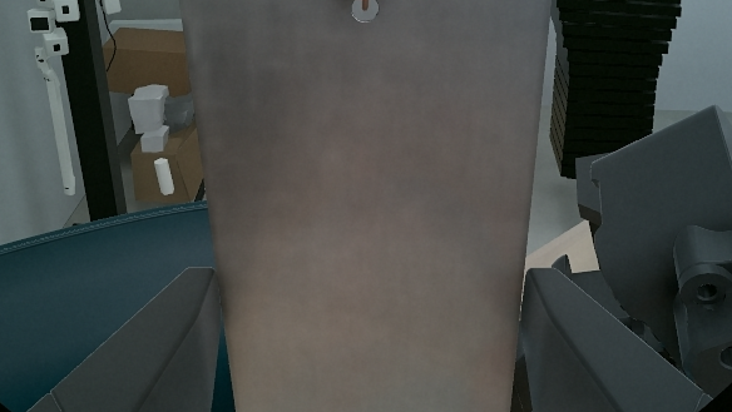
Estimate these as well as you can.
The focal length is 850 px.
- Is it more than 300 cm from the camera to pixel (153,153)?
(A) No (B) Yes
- (A) No
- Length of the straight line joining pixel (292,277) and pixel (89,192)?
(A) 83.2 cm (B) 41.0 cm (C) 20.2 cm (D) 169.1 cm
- (D) 169.1 cm
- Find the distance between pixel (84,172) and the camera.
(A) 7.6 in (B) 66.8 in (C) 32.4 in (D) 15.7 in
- (B) 66.8 in
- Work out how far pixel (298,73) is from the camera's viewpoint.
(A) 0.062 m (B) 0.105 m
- (B) 0.105 m
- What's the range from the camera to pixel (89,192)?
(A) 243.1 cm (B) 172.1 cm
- (B) 172.1 cm
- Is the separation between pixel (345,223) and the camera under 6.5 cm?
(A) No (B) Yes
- (A) No
